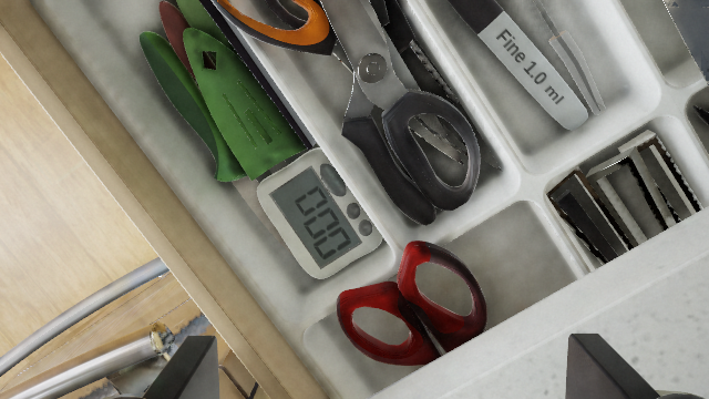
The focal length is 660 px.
how far till the fingertips are even with the red handled utensil at pixel [418, 311]
Answer in a sentence.
Answer: Along the gripper's pointing direction, the red handled utensil at pixel [418, 311] lies ahead of the fingertips by 245 mm.
Robot, how far are your fingertips from the open drawer at pixel [155, 196]? Answer in a sentence.
Answer: The open drawer at pixel [155, 196] is located 267 mm from the end effector's fingertips.
With depth held fixed, what translation aligns the gripper with the marker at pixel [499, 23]? Answer in a sentence.
Answer: Centering the claw on the marker means moving it 80 mm right and 110 mm up.
Determine how far the end effector tips are from the black handled shears. Answer in a sentence.
Answer: Distance from the claw tips to the black handled shears is estimated at 253 mm.
